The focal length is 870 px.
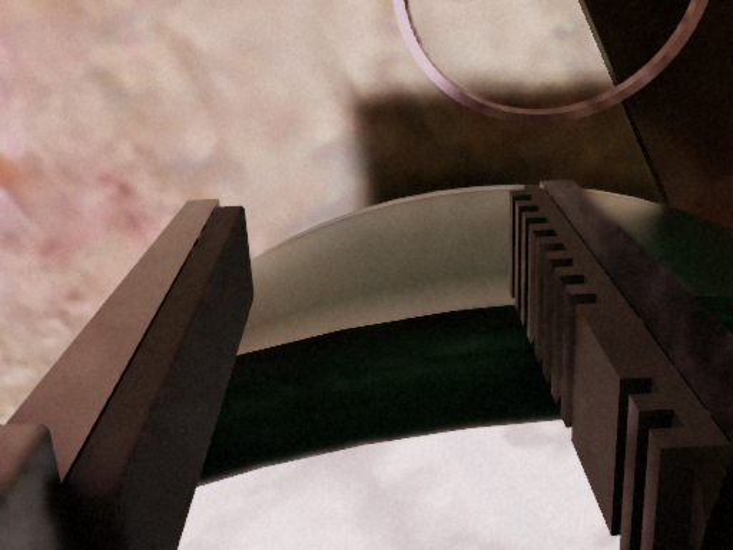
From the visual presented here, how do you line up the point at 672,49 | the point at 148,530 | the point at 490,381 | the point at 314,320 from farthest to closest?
the point at 672,49 → the point at 314,320 → the point at 490,381 → the point at 148,530

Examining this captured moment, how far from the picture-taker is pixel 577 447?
68 millimetres

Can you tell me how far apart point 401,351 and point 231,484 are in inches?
3.61

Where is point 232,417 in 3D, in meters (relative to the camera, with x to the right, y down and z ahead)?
(-0.019, 0.021, 0.126)

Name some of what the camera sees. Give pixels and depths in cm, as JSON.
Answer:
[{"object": "thin pink ring", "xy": [676, 36], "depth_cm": 23.9}]

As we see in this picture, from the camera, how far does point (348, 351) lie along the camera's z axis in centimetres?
12.7

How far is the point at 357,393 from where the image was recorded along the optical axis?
0.123 m

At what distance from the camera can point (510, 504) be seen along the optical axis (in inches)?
8.20

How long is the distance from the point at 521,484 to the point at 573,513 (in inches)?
0.63

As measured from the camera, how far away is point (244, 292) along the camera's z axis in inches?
3.70

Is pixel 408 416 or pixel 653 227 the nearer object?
pixel 408 416

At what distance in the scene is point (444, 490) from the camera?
0.680ft

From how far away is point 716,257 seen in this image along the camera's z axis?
0.203 m

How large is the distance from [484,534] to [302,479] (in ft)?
0.160

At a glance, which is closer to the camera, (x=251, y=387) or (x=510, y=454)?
(x=251, y=387)

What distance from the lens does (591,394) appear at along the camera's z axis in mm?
62

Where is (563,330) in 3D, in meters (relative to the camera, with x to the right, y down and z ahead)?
(0.017, 0.005, 0.073)

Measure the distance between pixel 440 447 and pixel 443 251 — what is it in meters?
0.045
